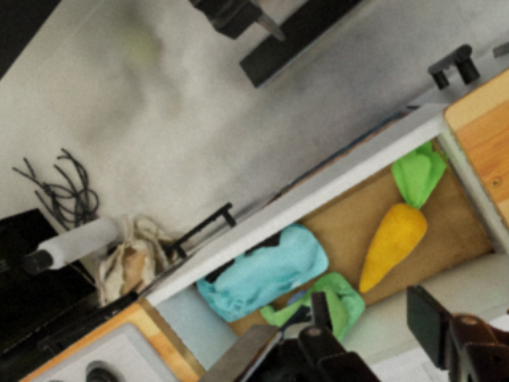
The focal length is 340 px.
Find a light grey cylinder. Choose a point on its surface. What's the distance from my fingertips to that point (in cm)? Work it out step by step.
Where the fingertips would meet: at (365, 304), depth ≈ 16.6 cm
Light grey cylinder: at (102, 234), depth ≈ 96.9 cm
Forward = object depth − fingertip depth = 96.9 − 16.6 = 80.3 cm
Right of the fingertips ≈ -58.7 cm
Down from the fingertips ≈ -0.8 cm
Straight-line distance = √(forward² + right² + down²) = √(80.3² + (-58.7)² + (-0.8)²) = 99.5 cm
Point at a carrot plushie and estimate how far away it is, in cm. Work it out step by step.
Pixel: (389, 244)
Opposite edges: (385, 213), (426, 226)
Span in the image = √((426 − 385)² + (226 − 213)²) = 43 px
Physical span ≈ 3.9 cm
Depth = focal length × physical span / span in the image = 340 × 3.9 / 43 = 30.8 cm
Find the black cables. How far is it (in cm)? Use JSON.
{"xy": [77, 198], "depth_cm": 100.6}
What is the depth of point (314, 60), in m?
0.759
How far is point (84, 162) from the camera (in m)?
0.976
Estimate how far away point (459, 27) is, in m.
0.682
